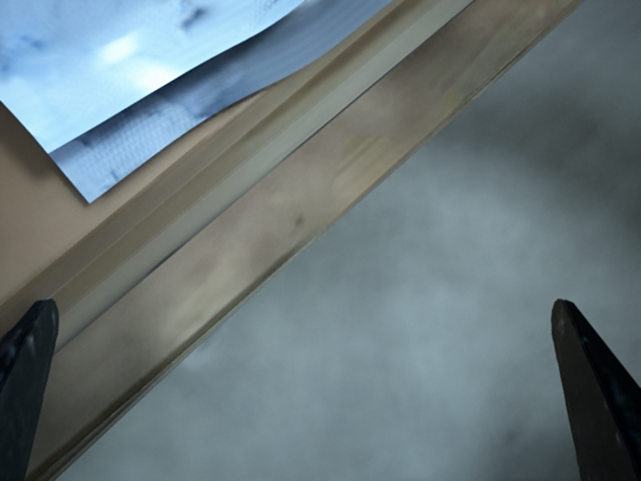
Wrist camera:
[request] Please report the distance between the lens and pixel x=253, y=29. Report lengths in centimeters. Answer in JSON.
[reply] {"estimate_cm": 14.7}
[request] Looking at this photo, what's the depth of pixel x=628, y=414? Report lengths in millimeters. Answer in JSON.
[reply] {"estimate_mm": 104}
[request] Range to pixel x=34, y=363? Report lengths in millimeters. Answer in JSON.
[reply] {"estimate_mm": 120}
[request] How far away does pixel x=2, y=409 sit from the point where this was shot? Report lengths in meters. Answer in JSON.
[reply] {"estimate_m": 0.108}
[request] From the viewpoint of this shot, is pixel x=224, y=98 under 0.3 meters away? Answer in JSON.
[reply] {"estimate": true}
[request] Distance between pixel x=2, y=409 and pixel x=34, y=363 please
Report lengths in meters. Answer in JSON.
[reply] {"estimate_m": 0.013}
